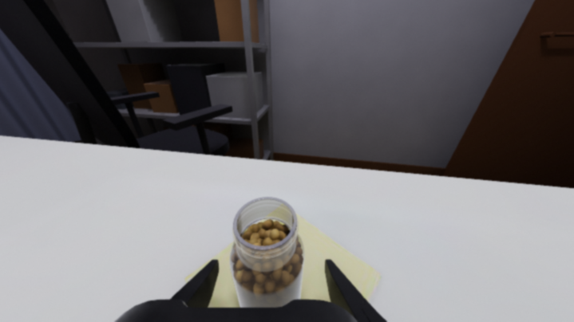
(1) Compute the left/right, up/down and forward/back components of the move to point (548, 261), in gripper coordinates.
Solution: Using the gripper's own axes, the move from the fingertips to point (548, 261) is 25.5cm to the right, 2.7cm down and 3.1cm forward.
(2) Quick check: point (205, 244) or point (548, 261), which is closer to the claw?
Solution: The closer one is point (205, 244).
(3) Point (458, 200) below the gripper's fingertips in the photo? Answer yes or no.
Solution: No.
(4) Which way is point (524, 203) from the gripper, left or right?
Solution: Should be right.
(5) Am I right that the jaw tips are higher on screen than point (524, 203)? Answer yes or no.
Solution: No.
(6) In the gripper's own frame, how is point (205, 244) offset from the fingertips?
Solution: It's 7.0cm to the left, 2.1cm down and 4.6cm forward in the gripper's frame.
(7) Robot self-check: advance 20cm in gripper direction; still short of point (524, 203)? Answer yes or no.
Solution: no
